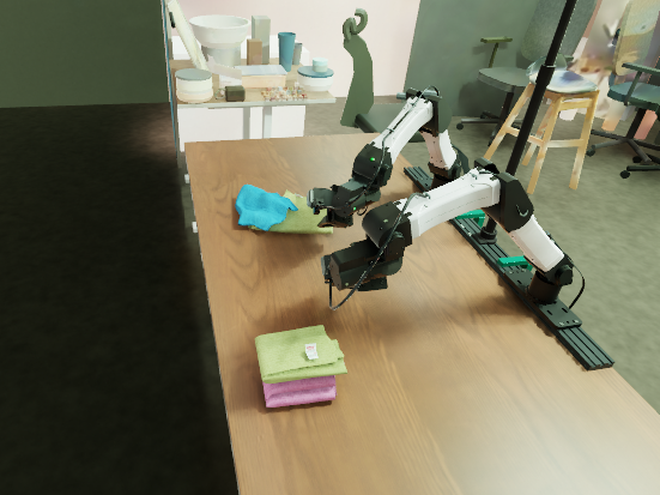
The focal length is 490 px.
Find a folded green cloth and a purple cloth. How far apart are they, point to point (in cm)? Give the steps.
Folded green cloth: at (316, 350), depth ≈ 90.0 cm
Purple cloth: at (290, 397), depth ≈ 88.7 cm
Offset in the image plane ≈ 9.5 cm
Depth offset = 90.0 - 88.7 = 1.3 cm
Distance = √(offset in the image plane² + depth offset²) = √(9.5² + 1.3²) = 9.6 cm
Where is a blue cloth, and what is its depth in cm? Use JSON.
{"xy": [272, 211], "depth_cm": 141.9}
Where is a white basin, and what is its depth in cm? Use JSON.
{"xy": [225, 25], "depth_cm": 273.5}
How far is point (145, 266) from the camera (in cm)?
240.4
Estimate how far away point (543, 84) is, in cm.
109.1
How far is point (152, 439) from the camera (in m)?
1.64
